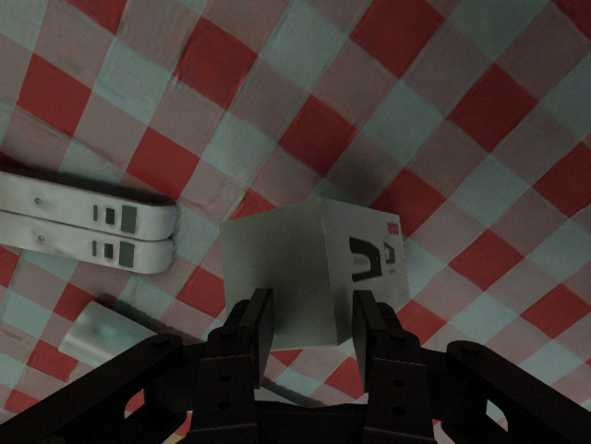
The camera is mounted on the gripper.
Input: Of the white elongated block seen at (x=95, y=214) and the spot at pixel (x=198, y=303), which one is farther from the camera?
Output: spot at pixel (x=198, y=303)
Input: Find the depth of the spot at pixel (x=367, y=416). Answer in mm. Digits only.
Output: 72
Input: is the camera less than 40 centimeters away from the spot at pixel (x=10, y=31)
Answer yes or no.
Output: Yes
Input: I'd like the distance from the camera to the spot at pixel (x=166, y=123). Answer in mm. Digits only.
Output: 257
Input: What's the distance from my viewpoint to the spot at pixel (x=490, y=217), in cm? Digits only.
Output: 27.8
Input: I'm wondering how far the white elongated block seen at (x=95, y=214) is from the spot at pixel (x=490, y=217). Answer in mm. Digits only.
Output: 283
